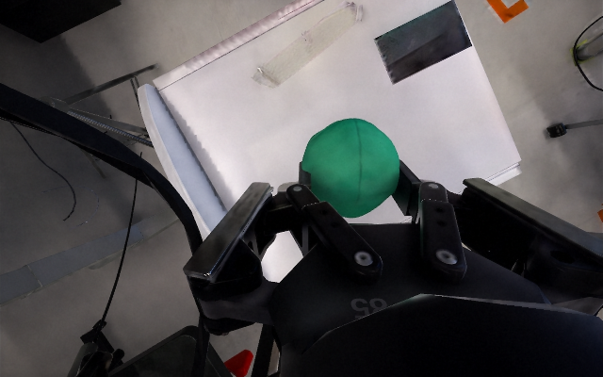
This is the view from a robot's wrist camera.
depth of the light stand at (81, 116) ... 66 centimeters.
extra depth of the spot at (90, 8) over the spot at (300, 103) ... 71 centimeters.
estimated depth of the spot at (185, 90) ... 24 centimeters.
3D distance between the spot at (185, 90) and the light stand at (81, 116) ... 65 centimeters.
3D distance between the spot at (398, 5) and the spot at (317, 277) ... 28 centimeters.
